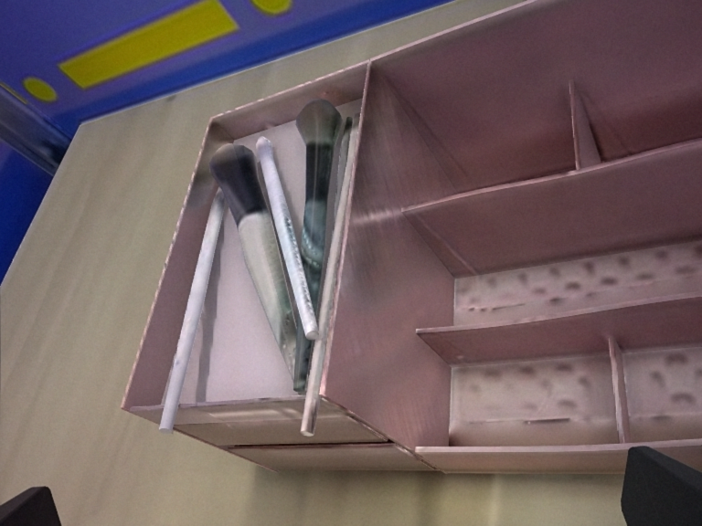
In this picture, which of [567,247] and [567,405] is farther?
[567,247]

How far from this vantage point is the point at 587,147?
286 millimetres

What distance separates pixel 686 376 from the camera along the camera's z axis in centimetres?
25.6

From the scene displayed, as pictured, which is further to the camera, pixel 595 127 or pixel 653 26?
pixel 595 127

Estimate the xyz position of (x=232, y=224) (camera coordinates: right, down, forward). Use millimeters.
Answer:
(-60, -20, 311)

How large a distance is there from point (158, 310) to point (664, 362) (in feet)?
0.731

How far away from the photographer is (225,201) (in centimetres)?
32.4

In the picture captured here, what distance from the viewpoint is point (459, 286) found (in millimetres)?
334

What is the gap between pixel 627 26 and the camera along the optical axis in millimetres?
257

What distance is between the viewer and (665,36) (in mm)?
259

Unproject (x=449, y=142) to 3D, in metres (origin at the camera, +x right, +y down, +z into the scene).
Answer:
(0.053, -0.065, 0.329)

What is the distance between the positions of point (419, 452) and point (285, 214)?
0.117 meters

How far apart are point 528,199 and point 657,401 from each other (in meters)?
0.100

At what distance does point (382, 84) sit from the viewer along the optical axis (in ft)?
0.965

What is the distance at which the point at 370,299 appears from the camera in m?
0.248

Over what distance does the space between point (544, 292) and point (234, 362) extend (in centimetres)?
15.5

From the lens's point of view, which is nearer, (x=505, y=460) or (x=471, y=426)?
(x=505, y=460)
